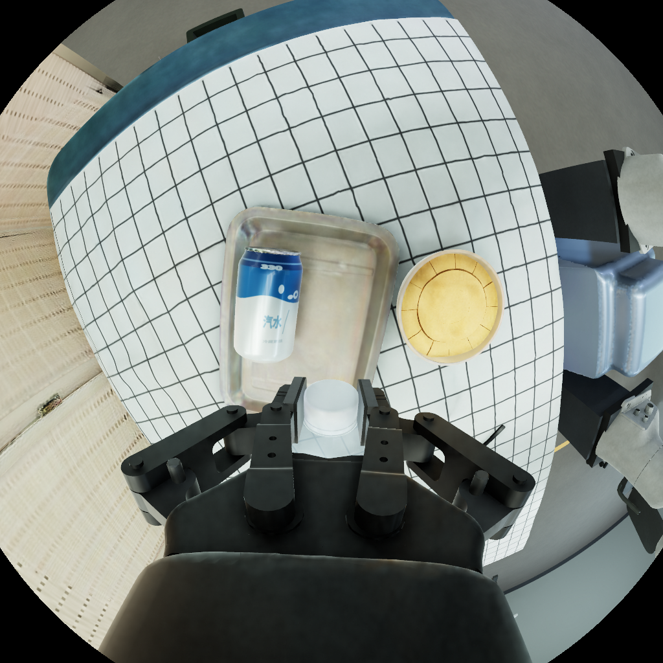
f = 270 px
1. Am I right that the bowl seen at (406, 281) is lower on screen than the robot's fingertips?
no
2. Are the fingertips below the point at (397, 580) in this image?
no
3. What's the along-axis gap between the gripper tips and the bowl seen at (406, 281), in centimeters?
10.2 centimeters
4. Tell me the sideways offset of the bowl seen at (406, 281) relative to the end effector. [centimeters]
right: 6.6 centimeters
